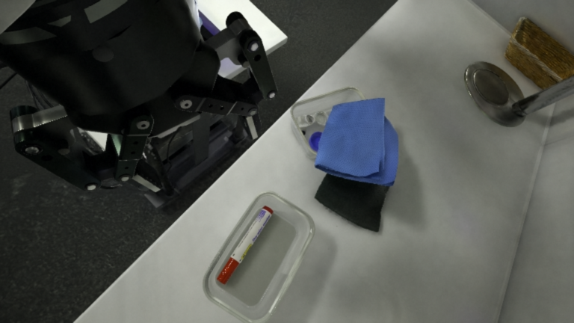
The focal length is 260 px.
Camera-wise, the clear container at (301, 109) or the marker at (260, 223), which is closer?
Options: the marker | the clear container
the marker
Give the depth of the blue towel at (362, 131) relative to the camera.
Options: 50 cm | 70 cm
50 cm
Give me the depth of pixel (507, 158).
Options: 123 cm | 68 cm
68 cm
Pixel (244, 205) or pixel (460, 268): which one is nearer the camera?
Options: pixel (460, 268) | pixel (244, 205)
pixel (244, 205)
How far off is pixel (507, 158) from the marker at (260, 223)?
Options: 134 cm | 67 cm | 268 cm | 536 cm
67 cm
Work out how far pixel (71, 246) is from the camera's viewpoint.
Options: 110 cm | 68 cm | 41 cm
110 cm
